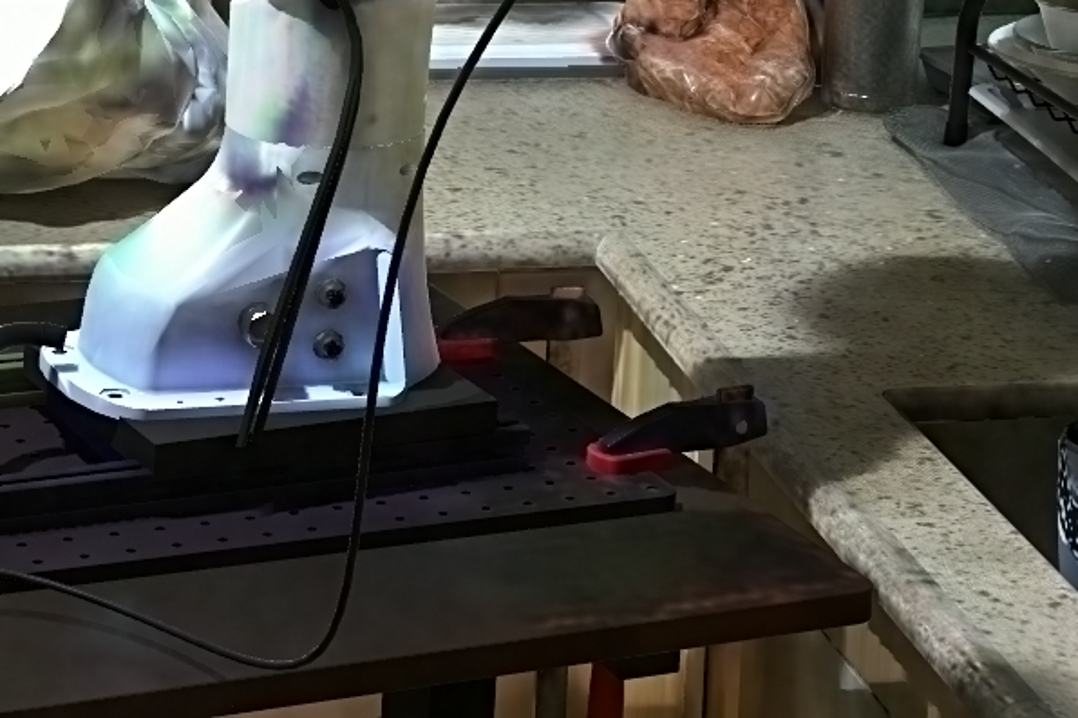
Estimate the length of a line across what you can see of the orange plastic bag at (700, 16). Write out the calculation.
Physical size ≈ 15.0 cm
Endpoints: (611, 30), (804, 0)
Size in pixels = √((804 - 611)² + (30 - 0)²) = 195 px
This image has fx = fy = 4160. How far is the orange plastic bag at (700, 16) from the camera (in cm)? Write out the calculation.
Distance from the camera = focal length × physical size / size in pixels = 4160 × 15.0 / 195 = 320.0 cm
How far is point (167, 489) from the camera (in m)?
2.22
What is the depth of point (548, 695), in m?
2.60
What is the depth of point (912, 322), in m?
2.63
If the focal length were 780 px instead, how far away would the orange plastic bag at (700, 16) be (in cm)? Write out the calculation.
Distance from the camera = focal length × physical size / size in pixels = 780 × 15.0 / 195 = 60.0 cm
